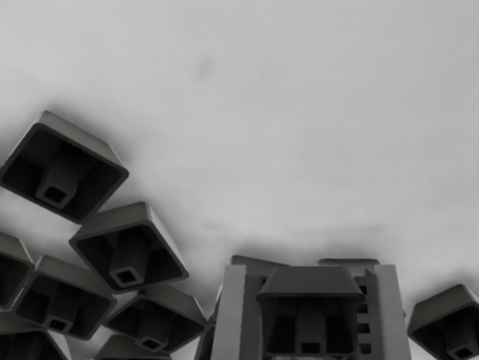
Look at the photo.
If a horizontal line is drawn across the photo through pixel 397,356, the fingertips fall above it.
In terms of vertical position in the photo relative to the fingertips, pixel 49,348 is further down.
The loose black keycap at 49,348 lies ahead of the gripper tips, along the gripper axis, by 0.019 m.
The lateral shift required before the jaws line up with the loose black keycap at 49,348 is 0.063 m left.
